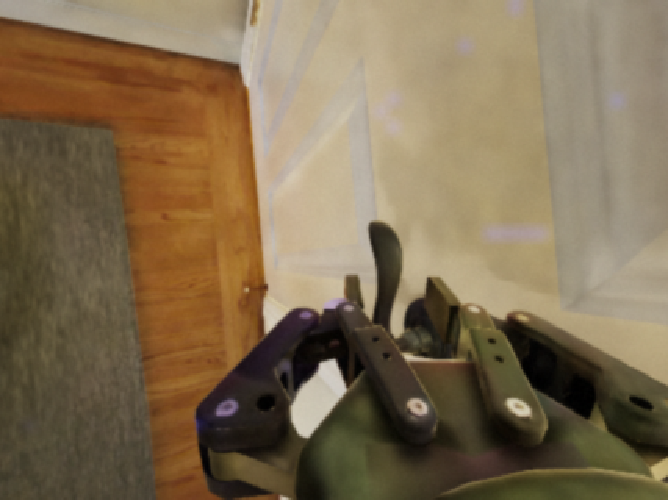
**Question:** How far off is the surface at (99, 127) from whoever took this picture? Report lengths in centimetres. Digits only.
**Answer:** 90.0

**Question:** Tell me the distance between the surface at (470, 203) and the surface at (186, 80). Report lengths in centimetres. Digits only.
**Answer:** 116.4

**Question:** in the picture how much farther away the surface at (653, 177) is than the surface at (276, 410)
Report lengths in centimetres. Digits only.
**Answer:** 3.8

